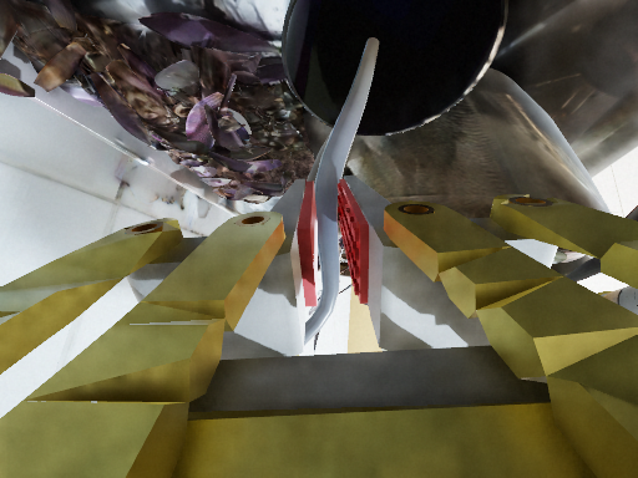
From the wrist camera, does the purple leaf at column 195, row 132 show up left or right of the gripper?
Relative to the gripper, the purple leaf at column 195, row 132 is on the left.

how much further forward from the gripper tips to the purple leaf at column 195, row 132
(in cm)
Looking down the gripper's axis, the fingertips are behind the purple leaf at column 195, row 132 by 15.9 cm.

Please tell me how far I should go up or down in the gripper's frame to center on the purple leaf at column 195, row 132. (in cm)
Seen from the wrist camera, the purple leaf at column 195, row 132 sits off the gripper axis vertically, at 2.7 cm up.

